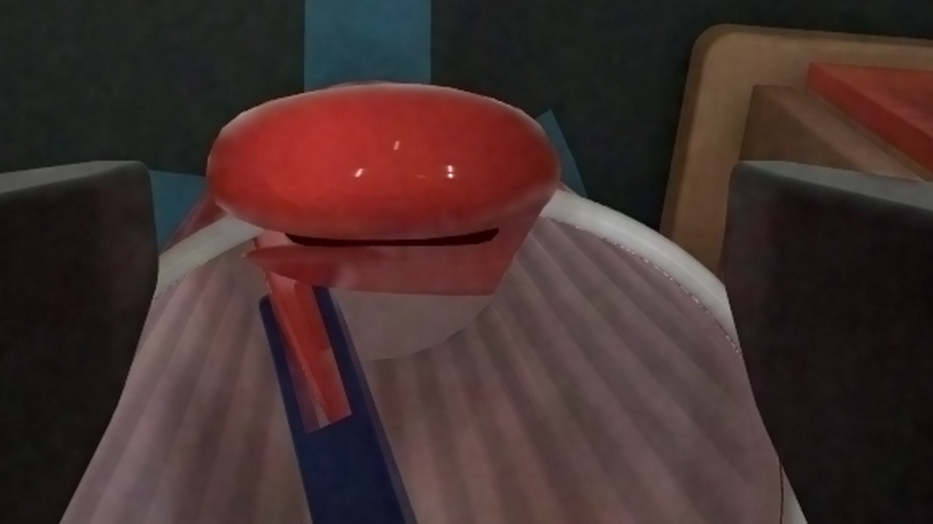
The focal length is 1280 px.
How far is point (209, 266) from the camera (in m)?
0.245
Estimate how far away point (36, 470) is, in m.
0.080
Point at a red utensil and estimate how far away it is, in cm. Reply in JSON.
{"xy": [378, 190], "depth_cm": 7.5}
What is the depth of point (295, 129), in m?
0.076
